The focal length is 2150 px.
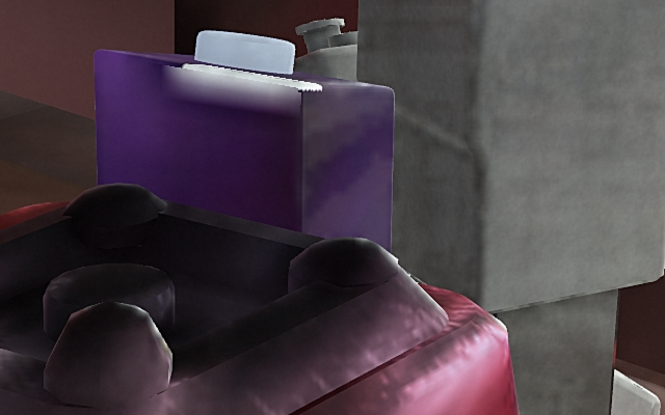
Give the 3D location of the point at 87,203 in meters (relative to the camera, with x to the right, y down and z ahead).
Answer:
(-0.068, -0.001, 0.602)

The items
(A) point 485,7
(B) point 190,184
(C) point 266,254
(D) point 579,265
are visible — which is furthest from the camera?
(D) point 579,265

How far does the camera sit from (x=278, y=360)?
1.723 ft

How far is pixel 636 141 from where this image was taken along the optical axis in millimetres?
1471

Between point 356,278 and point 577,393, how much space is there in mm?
1007

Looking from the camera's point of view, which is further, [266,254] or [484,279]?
[484,279]

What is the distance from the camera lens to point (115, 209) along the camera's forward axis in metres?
0.600

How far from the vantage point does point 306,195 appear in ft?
2.198

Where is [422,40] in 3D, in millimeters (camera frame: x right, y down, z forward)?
(60, -111, 1435)

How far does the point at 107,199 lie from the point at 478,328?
0.362 ft

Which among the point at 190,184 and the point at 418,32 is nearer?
the point at 190,184

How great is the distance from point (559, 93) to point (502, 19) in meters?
0.075

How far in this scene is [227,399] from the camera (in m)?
0.510

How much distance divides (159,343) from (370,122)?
224 millimetres

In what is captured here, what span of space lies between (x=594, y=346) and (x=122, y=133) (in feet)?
2.934

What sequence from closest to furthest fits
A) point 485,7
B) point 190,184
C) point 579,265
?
point 190,184 → point 485,7 → point 579,265

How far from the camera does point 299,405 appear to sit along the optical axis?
1.726 feet

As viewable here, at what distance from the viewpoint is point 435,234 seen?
4.845 ft

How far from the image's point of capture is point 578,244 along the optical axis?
1.475 metres

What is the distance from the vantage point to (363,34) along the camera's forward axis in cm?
150.4

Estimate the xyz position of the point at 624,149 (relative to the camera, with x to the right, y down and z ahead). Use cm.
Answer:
(19.9, -3.9, 146.9)

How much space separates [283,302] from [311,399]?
0.028 meters

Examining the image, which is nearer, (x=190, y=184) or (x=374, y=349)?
(x=374, y=349)
